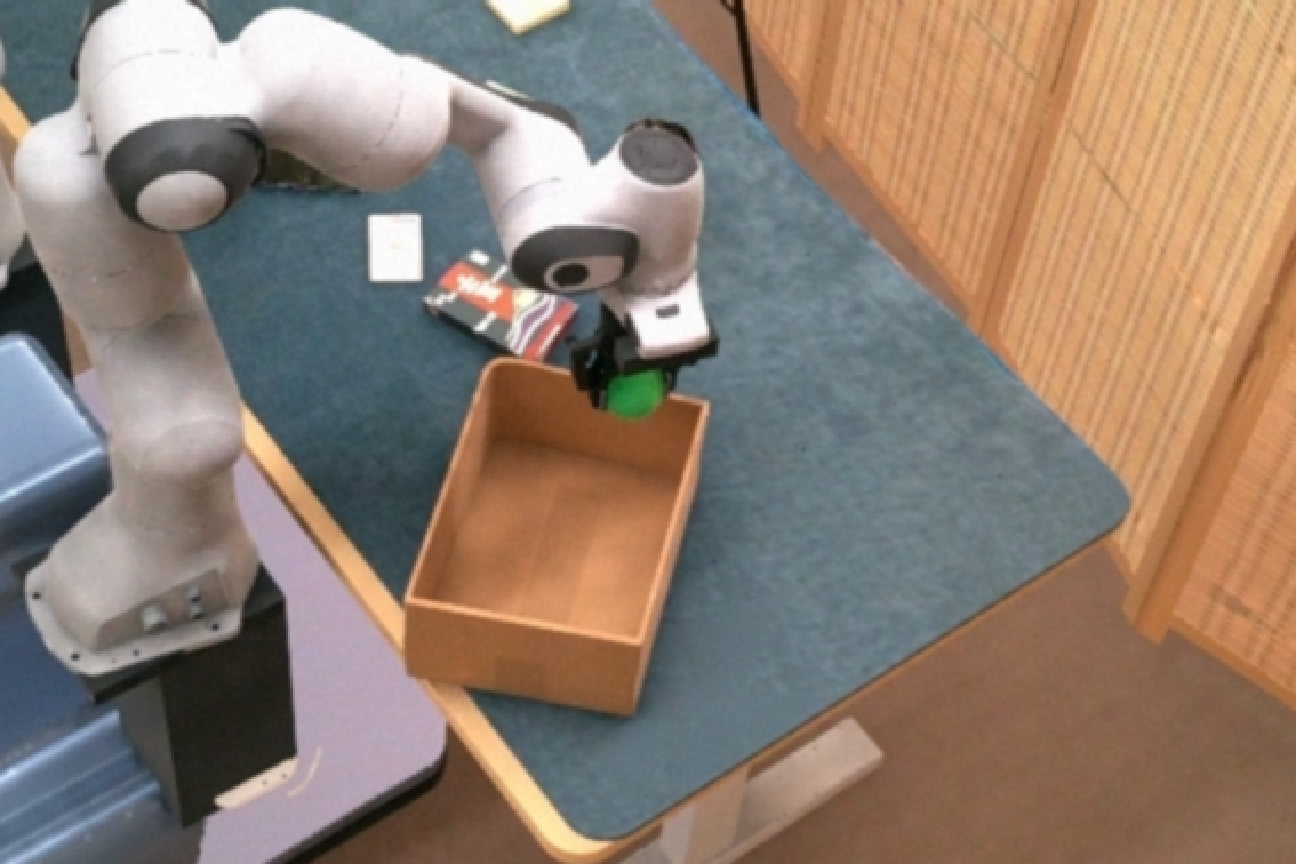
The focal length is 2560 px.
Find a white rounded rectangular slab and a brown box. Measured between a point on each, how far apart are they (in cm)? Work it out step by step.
White rounded rectangular slab: pixel (394, 266), depth: about 275.7 cm
Brown box: pixel (606, 517), depth: about 259.0 cm
Gap across the image: about 35.4 cm
Depth gap = 275.7 - 259.0 = 16.7 cm
Distance = sqrt(gap across the image^2 + depth gap^2) = sqrt(35.4^2 + 16.7^2) = 39.1 cm
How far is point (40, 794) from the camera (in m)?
2.75
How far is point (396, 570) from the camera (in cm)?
253.7
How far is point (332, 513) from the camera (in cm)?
257.0
